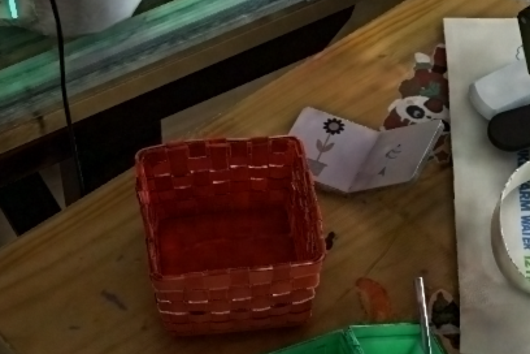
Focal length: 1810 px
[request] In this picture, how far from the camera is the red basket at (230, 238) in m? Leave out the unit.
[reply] 1.46
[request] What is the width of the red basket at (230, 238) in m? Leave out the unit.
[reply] 0.13
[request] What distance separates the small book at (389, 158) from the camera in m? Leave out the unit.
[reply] 1.48
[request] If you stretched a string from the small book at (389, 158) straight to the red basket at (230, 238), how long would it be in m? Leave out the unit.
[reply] 0.15
